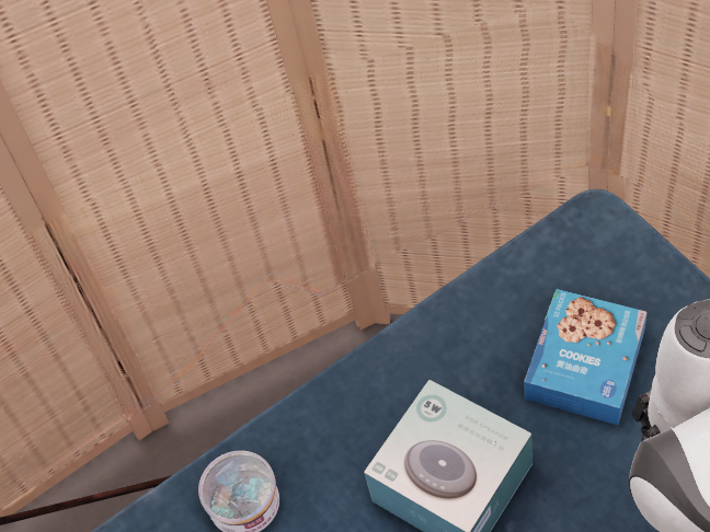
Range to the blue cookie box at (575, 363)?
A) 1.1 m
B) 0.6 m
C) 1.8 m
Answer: C
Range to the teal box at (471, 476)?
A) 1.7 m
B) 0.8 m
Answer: A
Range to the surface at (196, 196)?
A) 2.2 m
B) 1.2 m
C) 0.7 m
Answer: A
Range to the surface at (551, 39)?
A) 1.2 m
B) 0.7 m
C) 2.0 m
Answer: C
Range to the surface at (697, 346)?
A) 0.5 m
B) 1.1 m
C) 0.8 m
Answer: B
